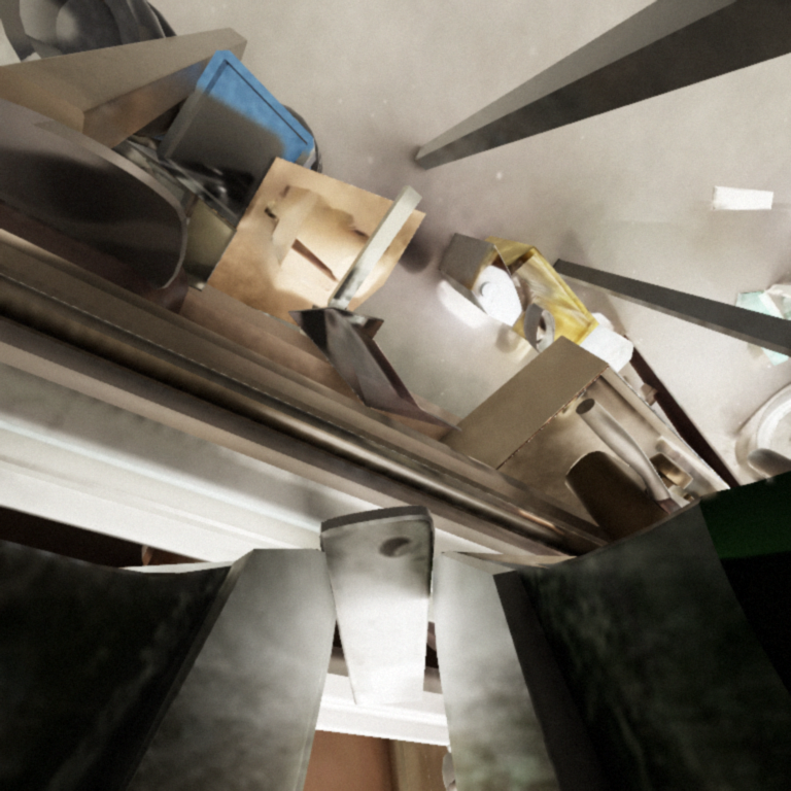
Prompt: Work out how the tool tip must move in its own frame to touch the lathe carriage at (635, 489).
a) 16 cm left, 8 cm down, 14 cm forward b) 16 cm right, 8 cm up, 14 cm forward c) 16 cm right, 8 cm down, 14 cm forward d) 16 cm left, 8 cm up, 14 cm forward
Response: c)

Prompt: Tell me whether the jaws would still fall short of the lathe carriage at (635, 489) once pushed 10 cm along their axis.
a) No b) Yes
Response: b)

